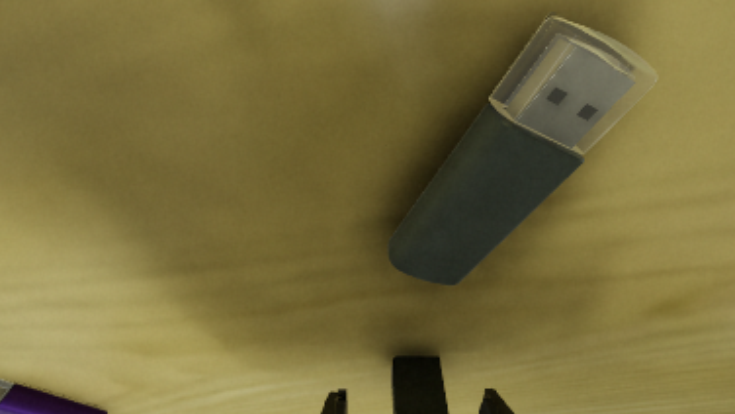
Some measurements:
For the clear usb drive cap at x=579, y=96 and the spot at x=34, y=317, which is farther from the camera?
the spot at x=34, y=317

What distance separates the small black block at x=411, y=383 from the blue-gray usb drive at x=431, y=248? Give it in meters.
about 0.065 meters

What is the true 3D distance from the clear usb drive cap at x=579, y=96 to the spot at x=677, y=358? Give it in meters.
about 0.127 meters

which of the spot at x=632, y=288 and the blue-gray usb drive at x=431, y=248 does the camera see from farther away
the spot at x=632, y=288

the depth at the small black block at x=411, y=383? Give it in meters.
about 0.107 meters

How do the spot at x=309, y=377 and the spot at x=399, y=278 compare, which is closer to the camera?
the spot at x=399, y=278

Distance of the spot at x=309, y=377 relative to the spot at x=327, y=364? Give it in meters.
about 0.014 meters

